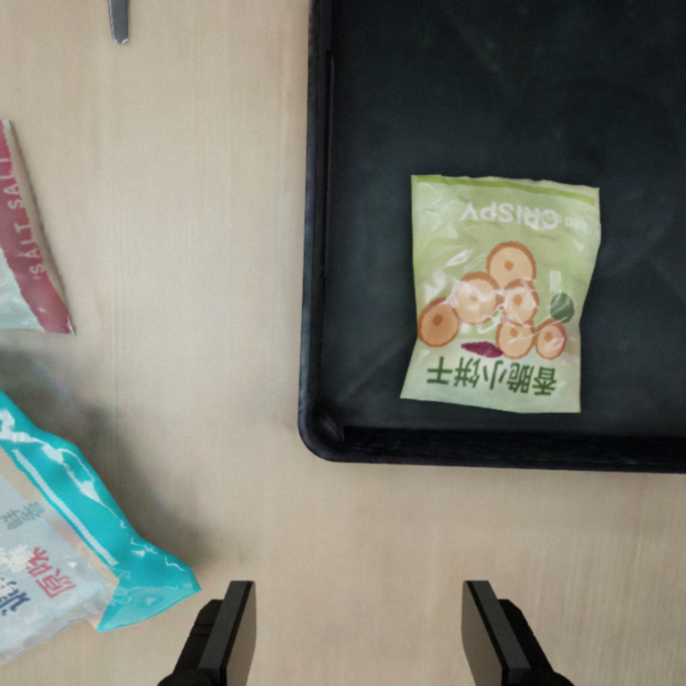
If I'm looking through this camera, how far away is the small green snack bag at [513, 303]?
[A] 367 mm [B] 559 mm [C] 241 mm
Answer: C
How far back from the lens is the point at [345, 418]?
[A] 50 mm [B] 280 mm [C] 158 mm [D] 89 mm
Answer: B
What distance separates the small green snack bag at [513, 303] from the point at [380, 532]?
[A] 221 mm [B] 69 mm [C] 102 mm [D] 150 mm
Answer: D
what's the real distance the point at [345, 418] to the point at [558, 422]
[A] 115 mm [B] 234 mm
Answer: A
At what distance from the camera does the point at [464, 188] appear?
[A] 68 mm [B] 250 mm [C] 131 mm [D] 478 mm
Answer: B
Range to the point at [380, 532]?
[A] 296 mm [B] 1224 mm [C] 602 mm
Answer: A
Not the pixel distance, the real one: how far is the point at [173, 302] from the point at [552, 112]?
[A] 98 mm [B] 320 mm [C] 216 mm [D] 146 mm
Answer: C
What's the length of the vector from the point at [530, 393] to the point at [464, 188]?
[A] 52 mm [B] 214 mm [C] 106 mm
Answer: C
